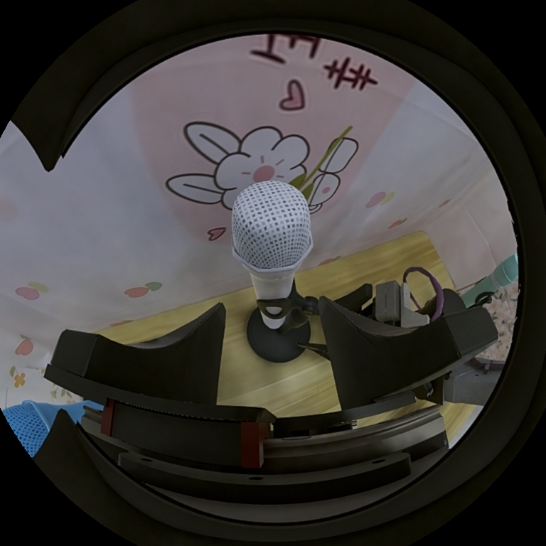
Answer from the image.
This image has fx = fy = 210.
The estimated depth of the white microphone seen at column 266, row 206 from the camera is 9.5 centimeters.
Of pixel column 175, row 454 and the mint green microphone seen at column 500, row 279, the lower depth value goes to pixel column 175, row 454.
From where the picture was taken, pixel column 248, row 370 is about 32.7 centimeters away.
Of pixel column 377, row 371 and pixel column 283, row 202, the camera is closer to pixel column 377, row 371.
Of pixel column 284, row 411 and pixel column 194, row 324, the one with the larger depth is pixel column 284, row 411.
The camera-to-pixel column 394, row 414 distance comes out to 32.0 centimeters.
